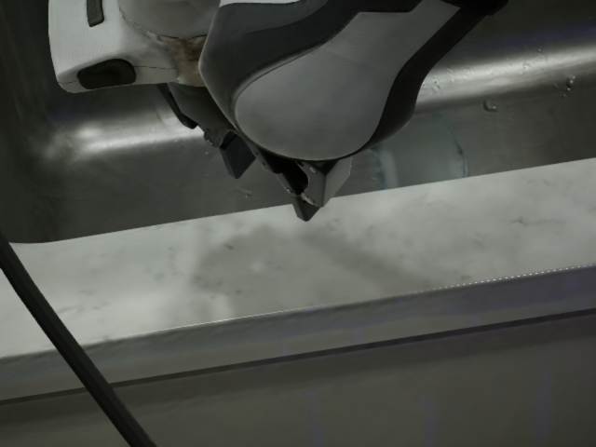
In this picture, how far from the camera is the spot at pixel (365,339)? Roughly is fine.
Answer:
118 cm.
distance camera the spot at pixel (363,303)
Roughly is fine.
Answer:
116 cm.
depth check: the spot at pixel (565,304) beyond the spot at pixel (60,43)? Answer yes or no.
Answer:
Yes.
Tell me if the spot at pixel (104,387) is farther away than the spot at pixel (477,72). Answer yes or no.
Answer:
No.
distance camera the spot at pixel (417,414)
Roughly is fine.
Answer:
126 cm.
